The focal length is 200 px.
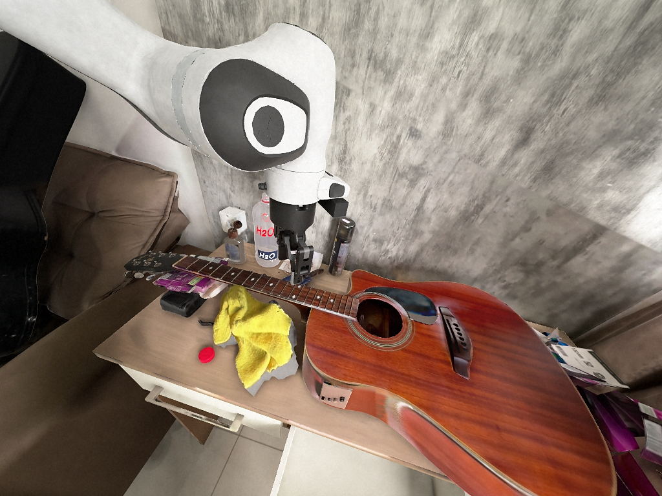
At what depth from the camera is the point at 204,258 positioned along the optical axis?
1.831 ft

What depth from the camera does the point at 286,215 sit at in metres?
0.30

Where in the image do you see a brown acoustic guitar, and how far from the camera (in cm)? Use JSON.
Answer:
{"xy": [492, 439], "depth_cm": 28.1}

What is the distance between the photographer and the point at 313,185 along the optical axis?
0.28 meters

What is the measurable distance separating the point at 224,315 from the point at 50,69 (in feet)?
3.42

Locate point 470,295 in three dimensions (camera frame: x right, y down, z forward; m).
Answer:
(0.366, 0.124, 0.523)

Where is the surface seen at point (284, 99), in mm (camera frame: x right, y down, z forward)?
(-41, -130, 174)

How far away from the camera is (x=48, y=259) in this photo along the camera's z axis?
811 mm

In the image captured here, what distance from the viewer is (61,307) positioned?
29.80 inches

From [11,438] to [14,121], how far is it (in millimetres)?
891

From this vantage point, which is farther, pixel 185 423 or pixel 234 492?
pixel 234 492

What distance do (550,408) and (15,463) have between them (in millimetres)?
1100

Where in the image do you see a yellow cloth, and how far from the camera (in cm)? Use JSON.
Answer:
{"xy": [269, 355], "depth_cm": 41.2}

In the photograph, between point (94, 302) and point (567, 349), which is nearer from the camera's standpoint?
point (567, 349)

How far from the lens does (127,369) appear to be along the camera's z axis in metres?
0.45

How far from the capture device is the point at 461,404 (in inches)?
12.29

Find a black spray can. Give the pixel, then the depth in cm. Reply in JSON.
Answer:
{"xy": [337, 268], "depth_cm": 66.6}

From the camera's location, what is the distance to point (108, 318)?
68.9cm

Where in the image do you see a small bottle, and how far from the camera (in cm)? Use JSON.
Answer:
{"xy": [235, 247], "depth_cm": 61.6}

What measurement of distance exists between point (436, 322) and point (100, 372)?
3.070 ft

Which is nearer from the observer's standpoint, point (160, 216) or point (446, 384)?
point (446, 384)
